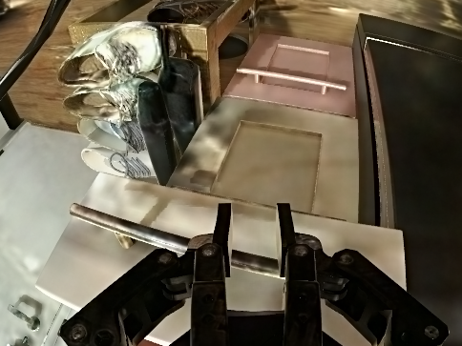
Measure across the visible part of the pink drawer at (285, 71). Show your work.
Physical size ≈ 23.5 cm
Opposite edges: (240, 64), (354, 82)
Size in the image = √((354 − 240)² + (82 − 64)²) = 115 px
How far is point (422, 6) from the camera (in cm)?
63.3
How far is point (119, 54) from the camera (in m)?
0.399
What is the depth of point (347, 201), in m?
0.368
